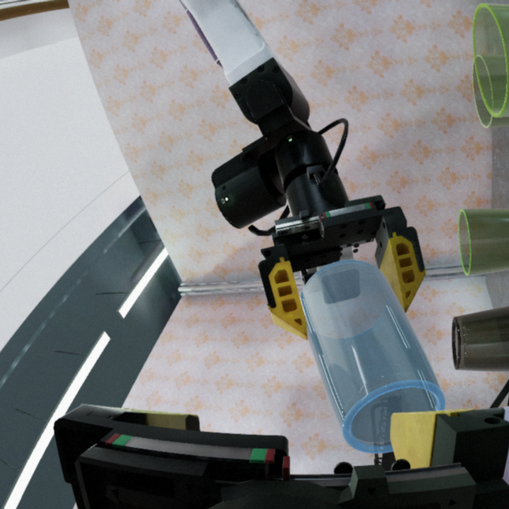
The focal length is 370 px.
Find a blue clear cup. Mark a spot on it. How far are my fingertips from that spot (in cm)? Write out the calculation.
Where the fingertips would meet: at (292, 431), depth: about 16.7 cm
Blue clear cup: at (364, 401), depth: about 18.6 cm
Forward = object depth - fingertip depth = 18.6 - 16.7 = 1.9 cm
Right of the fingertips: about 3.8 cm
Down from the fingertips: about -0.8 cm
Total distance = sqrt(forward^2 + right^2 + down^2) = sqrt(1.9^2 + 3.8^2 + (-0.8)^2) = 4.3 cm
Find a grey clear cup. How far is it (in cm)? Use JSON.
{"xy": [494, 341], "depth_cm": 33.5}
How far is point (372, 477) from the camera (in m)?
0.07
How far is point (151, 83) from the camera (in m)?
0.78
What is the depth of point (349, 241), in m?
0.33
